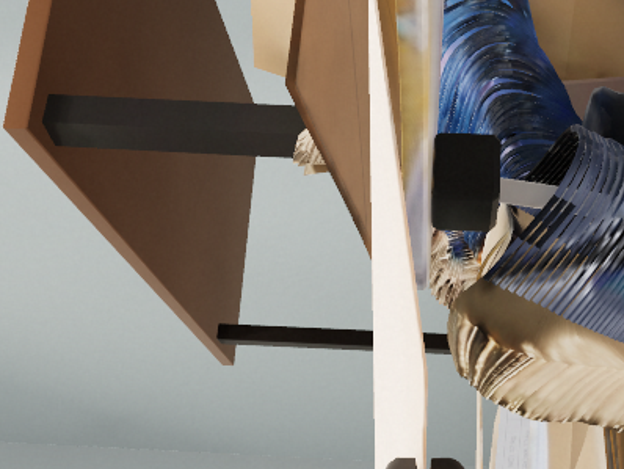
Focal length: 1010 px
Prompt: From the camera's viewpoint, is the light brown cardboard at (411,436) closer in than pixel (579,5)?
Response: Yes

Prompt: How far does the camera sit from pixel (308,91)?
Response: Depth: 11.8 in.

Prompt: depth from camera for pixel (515,151)
Response: The depth is 28.7 in.

Prompt: In terms of depth, which comes first from the camera: pixel (315,167) or pixel (491,369)?
Response: Pixel (491,369) is closest.

Prompt: How far does pixel (591,297) lie from the point of view of this shot?
Response: Maybe 24.8 in.

Prompt: How far away from the viewer does pixel (453,39) sit?
Response: Around 29.4 in.

